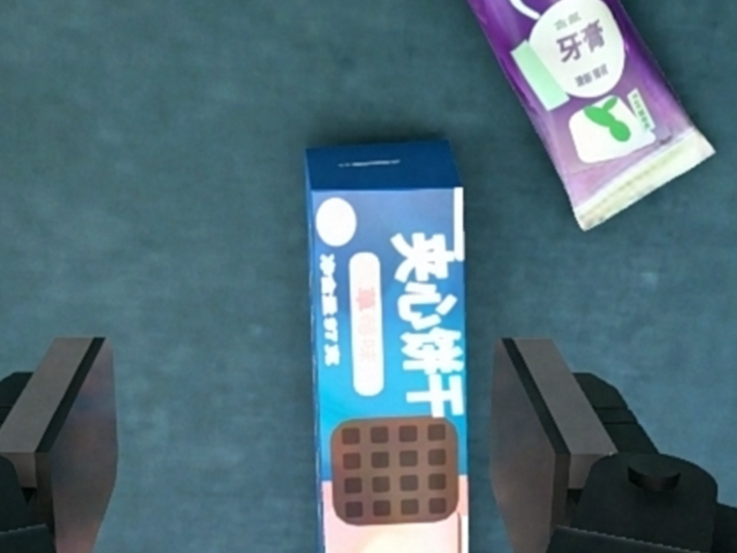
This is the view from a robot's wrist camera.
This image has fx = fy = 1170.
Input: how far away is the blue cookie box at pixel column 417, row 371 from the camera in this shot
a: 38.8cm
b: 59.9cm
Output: a
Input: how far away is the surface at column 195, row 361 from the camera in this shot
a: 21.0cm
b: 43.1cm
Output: b
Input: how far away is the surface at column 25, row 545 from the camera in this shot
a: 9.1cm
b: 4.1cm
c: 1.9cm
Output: a
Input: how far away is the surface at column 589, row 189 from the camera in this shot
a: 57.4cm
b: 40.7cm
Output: b
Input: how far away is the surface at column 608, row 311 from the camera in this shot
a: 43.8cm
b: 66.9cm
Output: a
